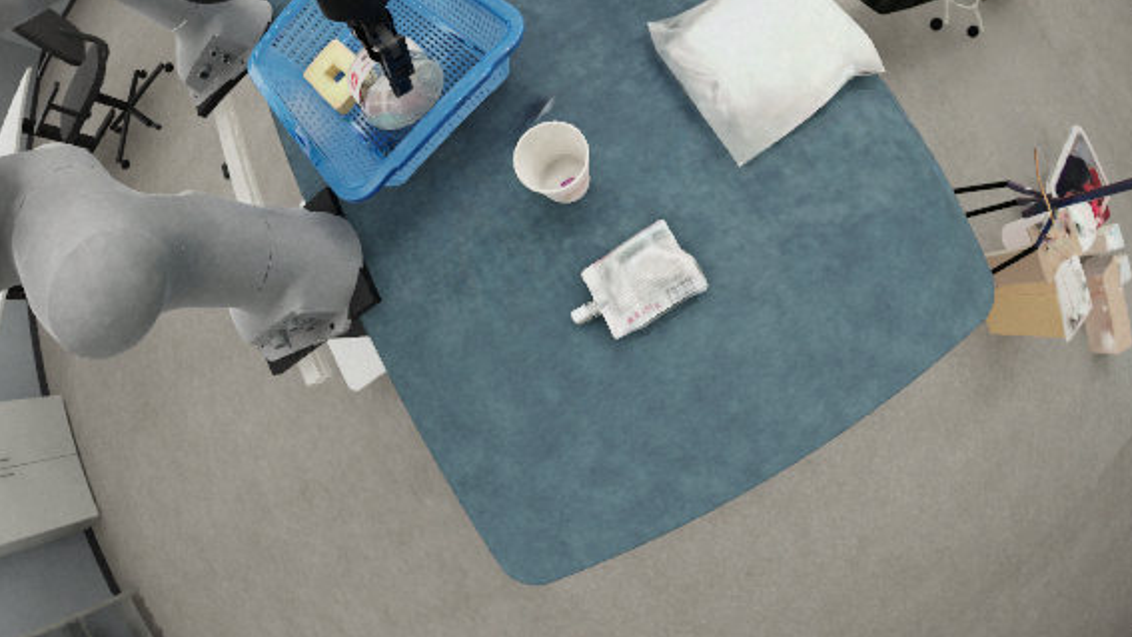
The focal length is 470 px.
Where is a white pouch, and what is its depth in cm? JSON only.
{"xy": [639, 270], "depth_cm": 44.6}
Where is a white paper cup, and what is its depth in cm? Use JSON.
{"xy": [558, 152], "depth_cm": 47.0}
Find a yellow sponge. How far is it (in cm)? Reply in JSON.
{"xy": [324, 70], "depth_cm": 53.8}
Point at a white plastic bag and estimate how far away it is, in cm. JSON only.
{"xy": [753, 28], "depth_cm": 39.6}
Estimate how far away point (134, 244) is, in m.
0.204
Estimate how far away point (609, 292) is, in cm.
46.0
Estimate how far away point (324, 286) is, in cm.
48.5
